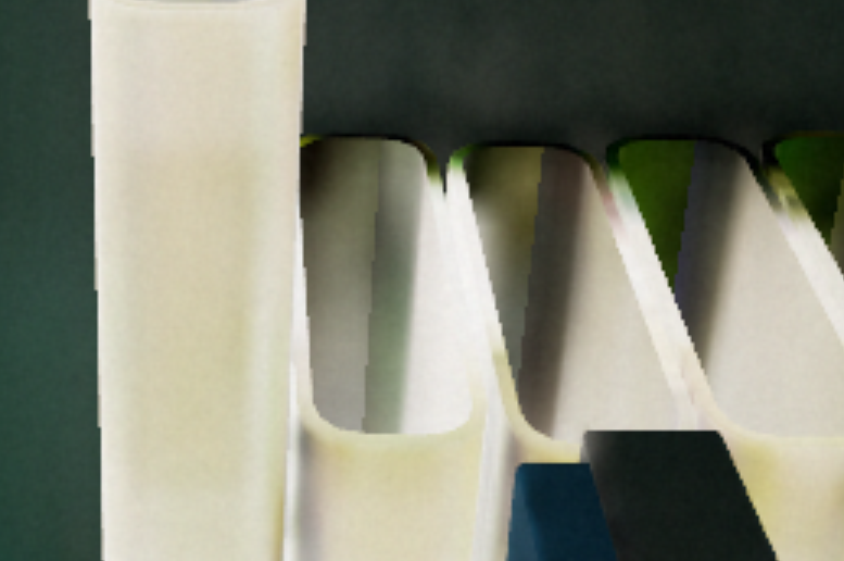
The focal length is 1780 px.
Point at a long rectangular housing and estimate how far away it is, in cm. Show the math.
Pixel: (200, 373)
Edges: (98, 278), (293, 278)
Size in the image = 293 - 98 = 195 px
True size: about 1.1 cm
Distance from the camera = focal length * true size / size in the image = 1780 * 1.1 / 195 = 10.0 cm
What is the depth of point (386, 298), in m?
0.150
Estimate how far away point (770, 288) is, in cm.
13.3
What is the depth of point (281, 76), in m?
0.097
